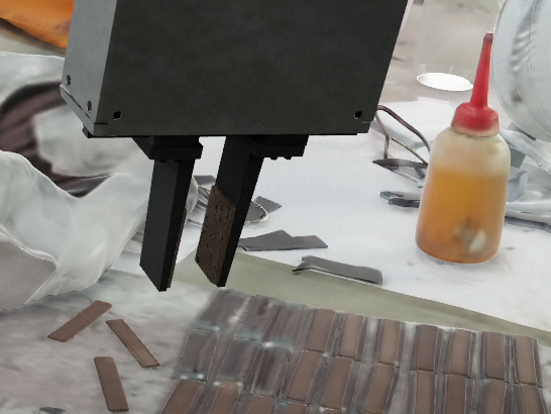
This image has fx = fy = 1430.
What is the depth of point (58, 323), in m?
0.898
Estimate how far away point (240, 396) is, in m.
0.835
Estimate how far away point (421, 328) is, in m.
0.944
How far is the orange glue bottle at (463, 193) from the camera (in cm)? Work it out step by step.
Physical size ≈ 9.6 cm
Edge pixels: (454, 263), (472, 136)
Size in pixels = √((472 − 454)² + (263 − 136)²) = 128 px
Distance = focal length × physical size / size in pixels = 1430 × 9.6 / 128 = 107.2 cm
